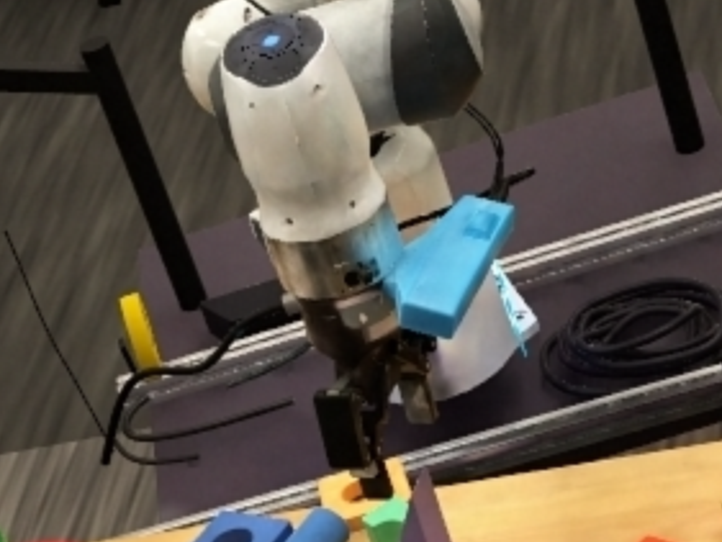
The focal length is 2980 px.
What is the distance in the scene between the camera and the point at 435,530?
216.9 cm

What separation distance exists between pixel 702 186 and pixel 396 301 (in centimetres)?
97.8

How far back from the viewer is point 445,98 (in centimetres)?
202.0

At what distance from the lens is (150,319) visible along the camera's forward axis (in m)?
3.008

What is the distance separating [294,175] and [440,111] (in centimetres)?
13.6

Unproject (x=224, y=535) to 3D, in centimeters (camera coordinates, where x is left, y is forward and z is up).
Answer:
(11.5, 250.4, -22.3)

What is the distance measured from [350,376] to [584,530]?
17.82 inches

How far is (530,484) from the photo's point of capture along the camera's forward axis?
2.495 meters

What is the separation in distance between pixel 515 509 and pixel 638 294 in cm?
37.2

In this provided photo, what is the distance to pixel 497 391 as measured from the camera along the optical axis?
2.722m

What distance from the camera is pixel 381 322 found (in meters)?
2.017

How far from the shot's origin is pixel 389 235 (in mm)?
1999

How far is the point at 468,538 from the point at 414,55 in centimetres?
58.4

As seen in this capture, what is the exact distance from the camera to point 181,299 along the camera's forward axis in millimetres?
2993

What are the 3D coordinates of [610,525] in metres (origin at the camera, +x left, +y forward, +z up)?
(-0.202, 2.416, -0.206)

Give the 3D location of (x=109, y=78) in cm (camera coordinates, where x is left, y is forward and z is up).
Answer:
(24.2, 286.1, 18.5)

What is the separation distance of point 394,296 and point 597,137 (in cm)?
108.5

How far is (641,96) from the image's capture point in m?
3.088
